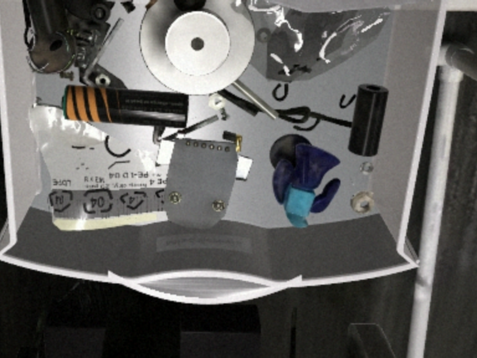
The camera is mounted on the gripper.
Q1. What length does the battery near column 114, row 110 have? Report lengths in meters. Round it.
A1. 0.05 meters

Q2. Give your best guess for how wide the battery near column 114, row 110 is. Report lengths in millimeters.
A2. 14 millimeters

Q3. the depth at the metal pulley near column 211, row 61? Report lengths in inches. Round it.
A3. 10 inches

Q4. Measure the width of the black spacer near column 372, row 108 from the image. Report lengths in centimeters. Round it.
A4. 1 centimeter

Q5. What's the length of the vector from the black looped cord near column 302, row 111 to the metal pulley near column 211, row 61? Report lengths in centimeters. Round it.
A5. 5 centimeters

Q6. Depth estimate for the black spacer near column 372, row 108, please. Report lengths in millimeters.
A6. 279 millimeters

